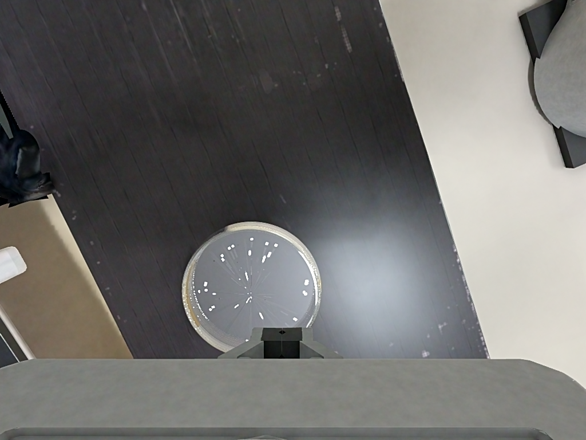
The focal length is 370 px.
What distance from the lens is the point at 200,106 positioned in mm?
249

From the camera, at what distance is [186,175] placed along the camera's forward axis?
258 mm

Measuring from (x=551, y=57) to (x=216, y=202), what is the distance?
363mm

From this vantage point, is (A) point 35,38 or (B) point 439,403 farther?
(A) point 35,38

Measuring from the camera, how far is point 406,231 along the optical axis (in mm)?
265

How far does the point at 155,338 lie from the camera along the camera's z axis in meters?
0.279

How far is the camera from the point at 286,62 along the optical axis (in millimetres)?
245

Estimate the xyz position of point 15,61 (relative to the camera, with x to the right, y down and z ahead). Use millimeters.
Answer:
(-181, -103, 244)

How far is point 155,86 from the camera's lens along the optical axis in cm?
24.7

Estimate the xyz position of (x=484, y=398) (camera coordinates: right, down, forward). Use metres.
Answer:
(0.058, 0.054, 0.113)

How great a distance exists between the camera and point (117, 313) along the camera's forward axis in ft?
0.905

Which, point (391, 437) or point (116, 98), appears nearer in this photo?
point (391, 437)

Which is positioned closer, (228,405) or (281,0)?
(228,405)

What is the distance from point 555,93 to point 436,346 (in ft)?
0.943

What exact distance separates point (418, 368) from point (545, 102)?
0.383 m

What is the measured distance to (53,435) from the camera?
101 mm

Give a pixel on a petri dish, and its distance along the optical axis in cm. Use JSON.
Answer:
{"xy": [225, 283], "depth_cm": 25.1}

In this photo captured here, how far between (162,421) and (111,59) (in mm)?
229
